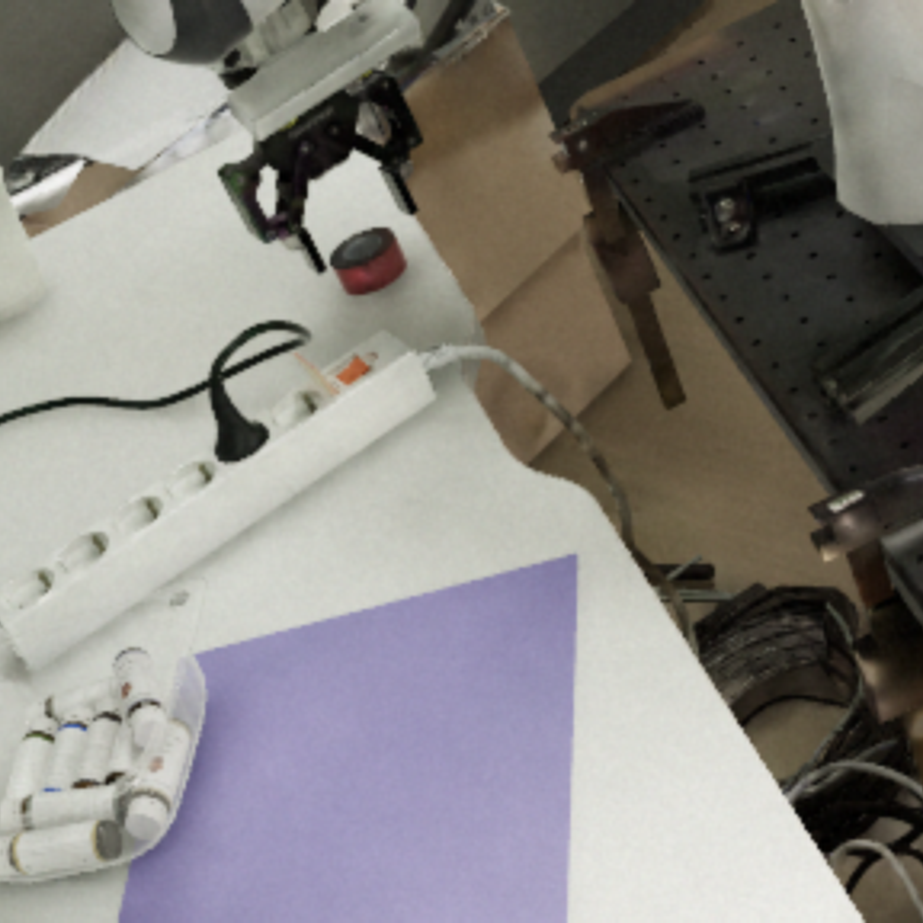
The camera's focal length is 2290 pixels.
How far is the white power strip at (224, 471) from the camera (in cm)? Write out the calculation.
Physical size ≈ 32.1 cm
Endpoints: (0, 625), (408, 346)
Size in pixels = sqrt((408 - 0)^2 + (625 - 346)^2) = 494 px
Depth = focal length * physical size / size in pixels = 2290 * 32.1 / 494 = 148.8 cm
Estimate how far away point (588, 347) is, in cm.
276.9
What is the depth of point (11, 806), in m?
1.299
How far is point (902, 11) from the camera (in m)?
1.226
